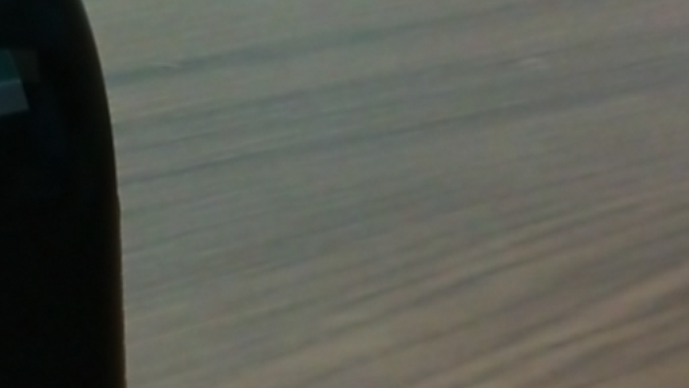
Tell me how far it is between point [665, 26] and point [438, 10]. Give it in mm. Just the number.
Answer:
42
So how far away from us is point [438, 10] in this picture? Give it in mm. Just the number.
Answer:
726
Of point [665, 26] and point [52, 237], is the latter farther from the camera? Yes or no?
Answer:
no
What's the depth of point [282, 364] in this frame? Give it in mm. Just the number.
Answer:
550
